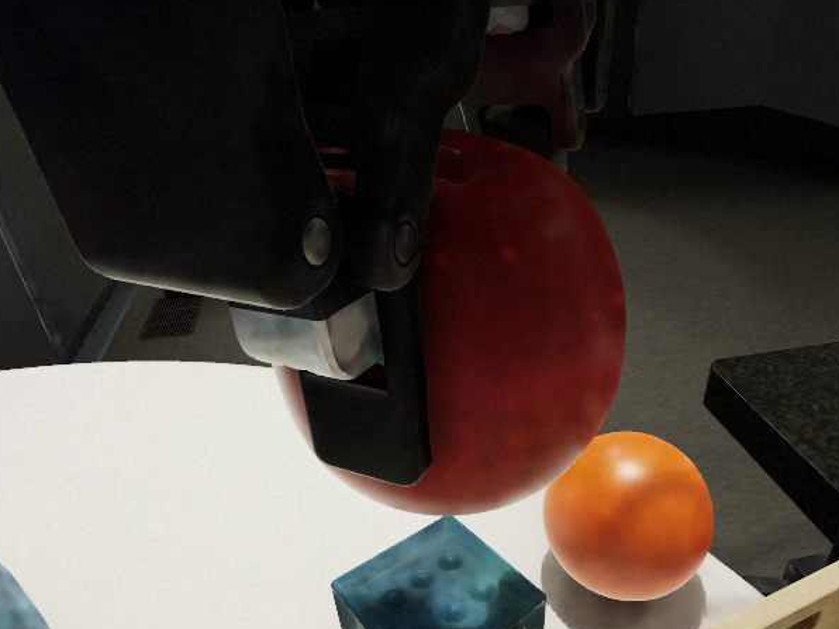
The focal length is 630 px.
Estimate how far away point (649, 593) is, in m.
0.250
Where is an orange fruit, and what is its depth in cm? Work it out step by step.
Location: (646, 531)
Endpoints: (574, 578), (689, 459)
Apparent size = sqrt((689 - 574)^2 + (578 - 459)^2) = 165 px
True size ≈ 6.8 cm
Distance = focal length * true size / apparent size = 630 * 6.8 / 165 = 26.0 cm
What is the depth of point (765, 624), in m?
0.207
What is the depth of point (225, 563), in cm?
30.4
